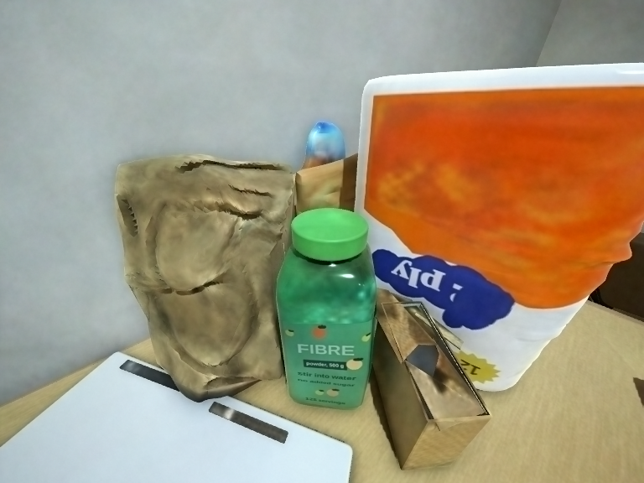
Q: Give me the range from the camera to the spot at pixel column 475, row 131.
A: 0.155 m
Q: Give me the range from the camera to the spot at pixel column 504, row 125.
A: 0.144 m
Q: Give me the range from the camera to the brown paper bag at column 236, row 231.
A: 0.207 m
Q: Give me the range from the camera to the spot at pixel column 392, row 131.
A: 0.189 m
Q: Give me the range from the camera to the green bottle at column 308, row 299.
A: 0.152 m
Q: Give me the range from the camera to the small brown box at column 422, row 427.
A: 0.149 m
